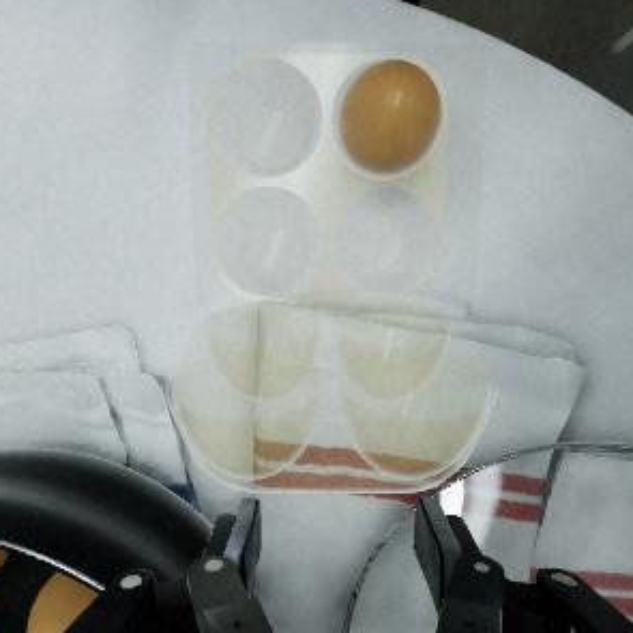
- measured depth of the egg at [387, 144]: 20.6 centimeters
- measured depth of pixel [31, 320]: 26.4 centimeters
- pixel [552, 601] or pixel [314, 503] in front: Pixel [552, 601]
- camera-to-pixel [546, 241] distance: 26.1 centimeters
- measured depth of pixel [475, 335]: 25.6 centimeters
